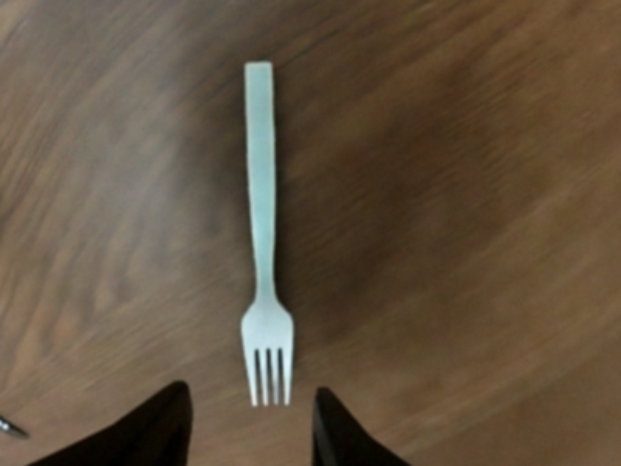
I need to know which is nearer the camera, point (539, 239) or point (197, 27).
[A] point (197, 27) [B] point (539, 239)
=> [A]
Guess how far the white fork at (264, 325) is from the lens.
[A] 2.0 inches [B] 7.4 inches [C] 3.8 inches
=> [B]
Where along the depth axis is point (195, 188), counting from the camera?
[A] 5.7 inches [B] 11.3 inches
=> [A]
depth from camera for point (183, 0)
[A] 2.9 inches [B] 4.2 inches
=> [B]
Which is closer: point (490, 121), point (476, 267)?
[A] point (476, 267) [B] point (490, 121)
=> [B]
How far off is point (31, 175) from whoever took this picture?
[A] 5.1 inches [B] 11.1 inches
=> [A]
